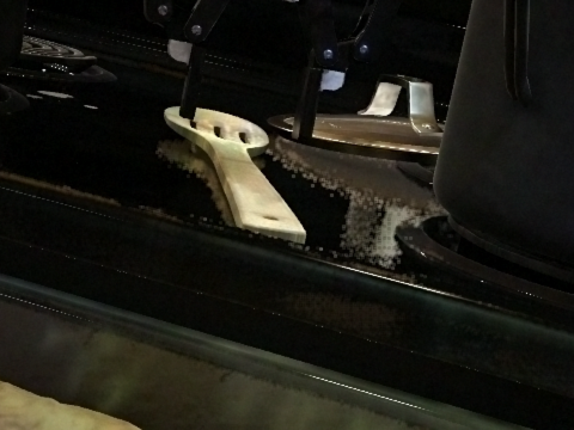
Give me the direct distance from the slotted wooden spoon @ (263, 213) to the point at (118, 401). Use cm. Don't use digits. ten centimetres
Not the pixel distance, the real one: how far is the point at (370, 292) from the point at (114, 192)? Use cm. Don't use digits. fourteen centimetres
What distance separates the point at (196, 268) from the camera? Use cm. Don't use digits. forty-seven centimetres
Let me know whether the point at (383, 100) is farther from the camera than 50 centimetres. yes
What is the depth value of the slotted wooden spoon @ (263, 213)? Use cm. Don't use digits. fifty-two centimetres
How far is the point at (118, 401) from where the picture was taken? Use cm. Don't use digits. forty-eight centimetres
